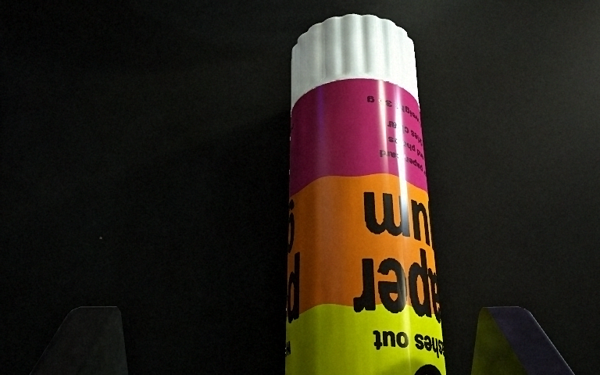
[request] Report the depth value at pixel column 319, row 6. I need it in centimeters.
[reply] 16.4
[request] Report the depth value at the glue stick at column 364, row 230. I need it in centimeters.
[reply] 10.0
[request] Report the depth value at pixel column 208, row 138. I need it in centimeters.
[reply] 14.5
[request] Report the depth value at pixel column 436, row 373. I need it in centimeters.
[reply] 9.3
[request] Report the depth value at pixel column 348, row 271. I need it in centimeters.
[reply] 9.7
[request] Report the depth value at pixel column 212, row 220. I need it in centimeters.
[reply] 13.5
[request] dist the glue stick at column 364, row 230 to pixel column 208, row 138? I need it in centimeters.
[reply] 6.2
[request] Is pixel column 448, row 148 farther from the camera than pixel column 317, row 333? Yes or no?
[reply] Yes.
